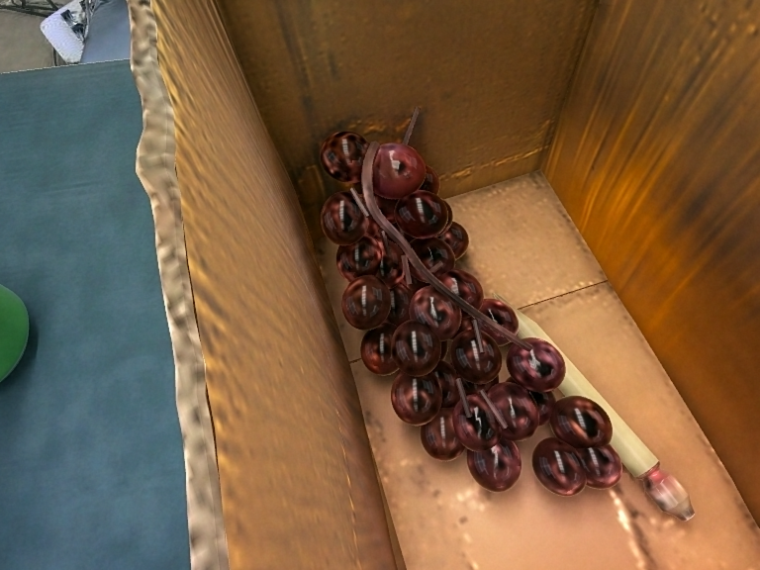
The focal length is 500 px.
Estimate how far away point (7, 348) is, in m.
0.21
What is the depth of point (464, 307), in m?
0.17
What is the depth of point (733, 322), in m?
0.15
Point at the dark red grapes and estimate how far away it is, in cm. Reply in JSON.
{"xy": [409, 279], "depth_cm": 17.3}
